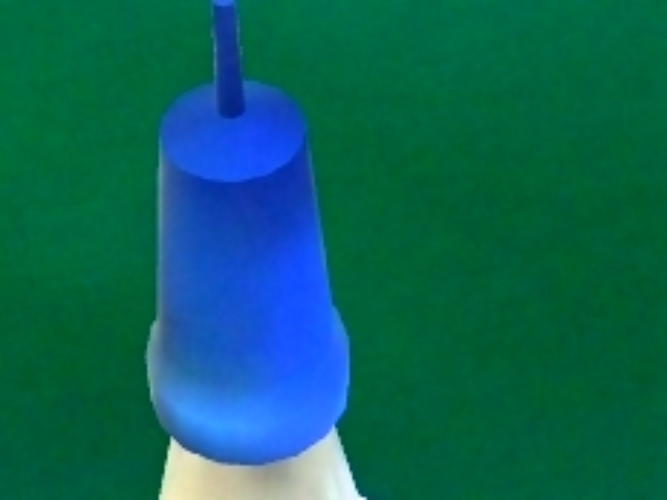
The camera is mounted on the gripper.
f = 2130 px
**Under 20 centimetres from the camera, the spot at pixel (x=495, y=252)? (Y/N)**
N

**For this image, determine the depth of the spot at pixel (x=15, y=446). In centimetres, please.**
29.0

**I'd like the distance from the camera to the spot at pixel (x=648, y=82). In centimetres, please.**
33.8

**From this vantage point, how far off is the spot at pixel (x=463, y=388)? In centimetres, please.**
29.6

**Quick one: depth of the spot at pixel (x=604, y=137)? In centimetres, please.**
32.9

